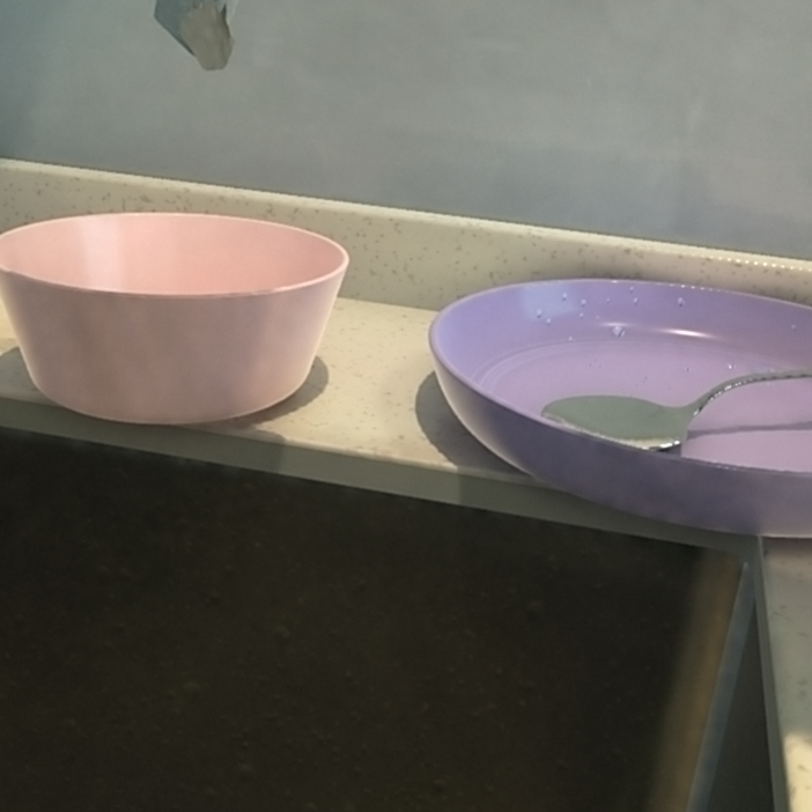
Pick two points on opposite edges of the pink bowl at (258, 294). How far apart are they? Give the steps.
True size ≈ 9.8 cm
Opposite edges: (9, 318), (328, 318)
Size in the image = 328 - 9 = 319 px
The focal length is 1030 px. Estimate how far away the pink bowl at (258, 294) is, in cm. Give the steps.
Distance from the camera = focal length * true size / size in the image = 1030 * 9.8 / 319 = 31.6 cm
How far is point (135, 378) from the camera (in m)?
0.31
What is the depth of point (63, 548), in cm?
35.7
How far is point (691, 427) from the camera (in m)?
0.36
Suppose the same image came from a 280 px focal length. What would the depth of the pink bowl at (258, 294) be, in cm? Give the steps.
Distance from the camera = focal length * true size / size in the image = 280 * 9.8 / 319 = 8.6 cm
